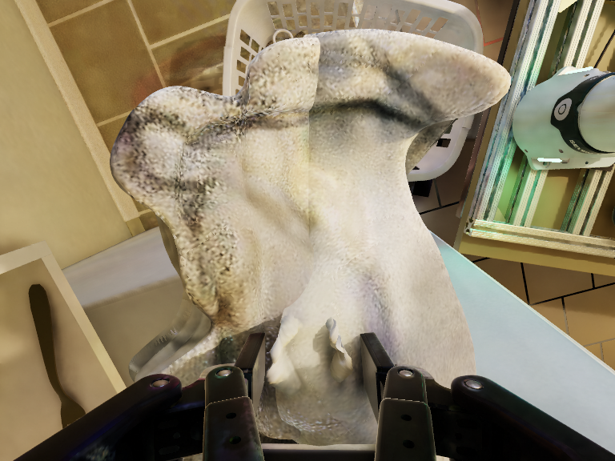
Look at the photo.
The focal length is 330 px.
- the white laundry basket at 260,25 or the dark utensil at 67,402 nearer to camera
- the dark utensil
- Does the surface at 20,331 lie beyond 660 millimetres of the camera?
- nope
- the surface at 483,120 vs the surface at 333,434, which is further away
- the surface at 483,120
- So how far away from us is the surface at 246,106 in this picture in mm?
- about 152 millimetres
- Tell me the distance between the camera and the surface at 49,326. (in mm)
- about 300 millimetres
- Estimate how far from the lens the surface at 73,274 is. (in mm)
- about 569 millimetres
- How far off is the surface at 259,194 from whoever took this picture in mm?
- about 164 millimetres
